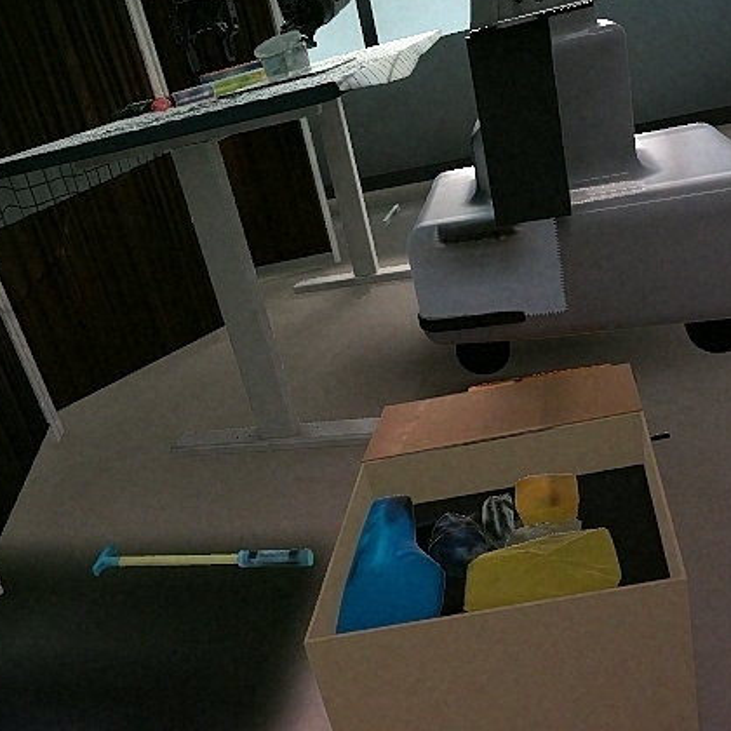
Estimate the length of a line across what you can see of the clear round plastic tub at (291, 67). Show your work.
True size ~ 9.1 cm
Opposite edges: (264, 68), (307, 55)
Size in pixels = sqrt((307 - 264)**2 + (68 - 55)**2) = 45 px
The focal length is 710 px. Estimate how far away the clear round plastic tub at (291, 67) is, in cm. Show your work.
Depth = focal length * true size / size in pixels = 710 * 9.1 / 45 = 143.6 cm
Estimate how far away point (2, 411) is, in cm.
160.8
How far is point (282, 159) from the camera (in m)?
2.630
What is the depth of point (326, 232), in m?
2.717
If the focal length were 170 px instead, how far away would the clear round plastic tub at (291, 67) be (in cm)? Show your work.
Depth = focal length * true size / size in pixels = 170 * 9.1 / 45 = 34.4 cm
